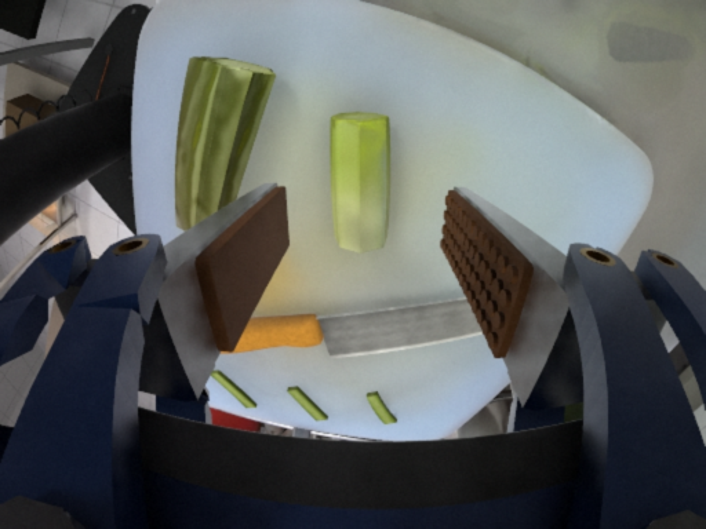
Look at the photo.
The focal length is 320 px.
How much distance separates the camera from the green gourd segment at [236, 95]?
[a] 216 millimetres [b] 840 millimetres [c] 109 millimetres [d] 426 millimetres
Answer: [c] 109 millimetres
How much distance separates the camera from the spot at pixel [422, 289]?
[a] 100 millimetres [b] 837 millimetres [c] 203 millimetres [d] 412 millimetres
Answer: [c] 203 millimetres
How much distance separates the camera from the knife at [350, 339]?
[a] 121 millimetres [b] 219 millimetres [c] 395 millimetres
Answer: [b] 219 millimetres
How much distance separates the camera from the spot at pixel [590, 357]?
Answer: 22 millimetres
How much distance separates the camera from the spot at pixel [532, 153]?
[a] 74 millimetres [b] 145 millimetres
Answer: [b] 145 millimetres
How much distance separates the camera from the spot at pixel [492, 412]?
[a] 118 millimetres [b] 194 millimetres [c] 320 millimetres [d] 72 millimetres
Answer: [c] 320 millimetres
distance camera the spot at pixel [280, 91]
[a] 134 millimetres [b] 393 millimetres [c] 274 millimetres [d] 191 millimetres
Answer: [a] 134 millimetres
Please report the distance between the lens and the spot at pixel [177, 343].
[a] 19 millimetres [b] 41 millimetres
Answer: [b] 41 millimetres
